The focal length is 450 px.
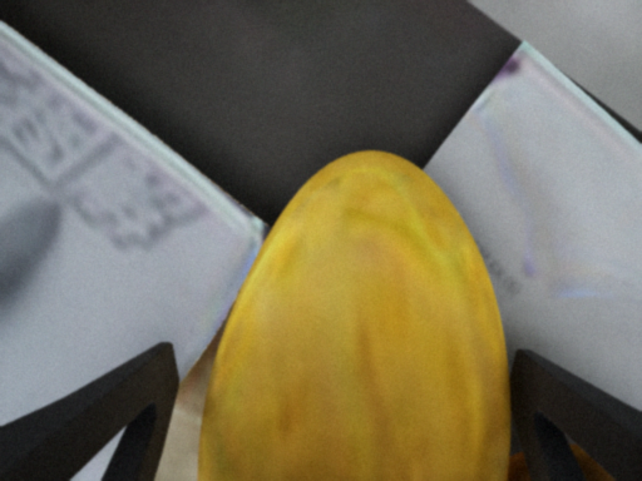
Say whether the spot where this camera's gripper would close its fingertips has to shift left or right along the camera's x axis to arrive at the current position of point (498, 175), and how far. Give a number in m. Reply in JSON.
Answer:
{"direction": "right", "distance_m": 0.048}

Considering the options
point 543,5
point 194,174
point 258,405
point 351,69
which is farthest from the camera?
point 543,5

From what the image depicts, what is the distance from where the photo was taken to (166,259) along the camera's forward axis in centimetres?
12.8

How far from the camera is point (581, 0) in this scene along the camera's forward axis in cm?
19.0

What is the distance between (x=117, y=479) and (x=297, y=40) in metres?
0.137

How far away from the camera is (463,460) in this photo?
94 millimetres

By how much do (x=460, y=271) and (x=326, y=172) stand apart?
1.57 inches

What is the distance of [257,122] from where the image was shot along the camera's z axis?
15.5 cm

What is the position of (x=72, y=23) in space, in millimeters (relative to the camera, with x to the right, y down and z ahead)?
(-93, -81, 168)

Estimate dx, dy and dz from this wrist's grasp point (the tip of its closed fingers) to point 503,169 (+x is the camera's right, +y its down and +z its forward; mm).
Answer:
(49, -53, 20)

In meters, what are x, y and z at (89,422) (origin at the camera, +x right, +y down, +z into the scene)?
(-0.039, 0.031, 0.077)

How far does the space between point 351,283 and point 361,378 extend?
20 mm

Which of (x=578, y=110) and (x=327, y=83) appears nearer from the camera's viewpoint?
(x=578, y=110)

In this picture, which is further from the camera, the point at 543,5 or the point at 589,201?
the point at 543,5

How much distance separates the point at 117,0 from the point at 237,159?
3.02 inches

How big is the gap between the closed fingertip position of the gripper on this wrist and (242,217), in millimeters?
46

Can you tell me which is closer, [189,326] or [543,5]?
[189,326]

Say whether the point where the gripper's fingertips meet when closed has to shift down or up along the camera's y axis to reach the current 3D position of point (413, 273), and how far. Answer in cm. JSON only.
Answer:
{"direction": "up", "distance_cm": 2.4}

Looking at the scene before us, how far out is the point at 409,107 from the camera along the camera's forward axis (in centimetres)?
14.7

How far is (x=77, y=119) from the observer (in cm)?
13.1

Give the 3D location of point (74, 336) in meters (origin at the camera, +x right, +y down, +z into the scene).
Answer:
(-0.074, 0.029, 0.135)

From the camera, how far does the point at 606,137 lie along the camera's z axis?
130 millimetres

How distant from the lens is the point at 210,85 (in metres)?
0.158

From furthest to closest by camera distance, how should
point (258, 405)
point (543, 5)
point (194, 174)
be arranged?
point (543, 5), point (194, 174), point (258, 405)

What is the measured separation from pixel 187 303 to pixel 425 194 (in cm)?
7.2

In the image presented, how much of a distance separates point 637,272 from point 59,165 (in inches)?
6.75

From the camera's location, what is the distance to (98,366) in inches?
5.26
